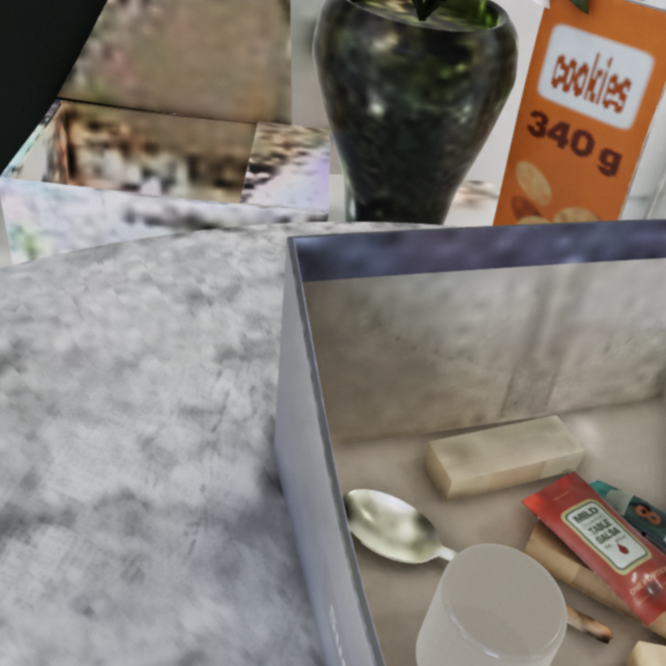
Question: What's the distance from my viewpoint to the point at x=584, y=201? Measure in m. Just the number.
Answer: 0.605

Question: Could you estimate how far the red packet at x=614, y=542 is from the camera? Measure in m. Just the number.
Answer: 0.297

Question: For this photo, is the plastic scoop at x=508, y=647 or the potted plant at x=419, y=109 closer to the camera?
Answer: plastic scoop

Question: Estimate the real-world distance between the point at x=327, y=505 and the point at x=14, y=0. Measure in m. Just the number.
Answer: 0.568

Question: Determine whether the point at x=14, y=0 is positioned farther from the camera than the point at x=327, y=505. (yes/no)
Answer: Yes

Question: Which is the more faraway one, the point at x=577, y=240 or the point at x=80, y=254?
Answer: point at x=80, y=254

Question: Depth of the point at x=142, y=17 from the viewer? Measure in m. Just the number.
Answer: 0.577

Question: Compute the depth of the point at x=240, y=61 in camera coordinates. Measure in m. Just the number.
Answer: 0.610

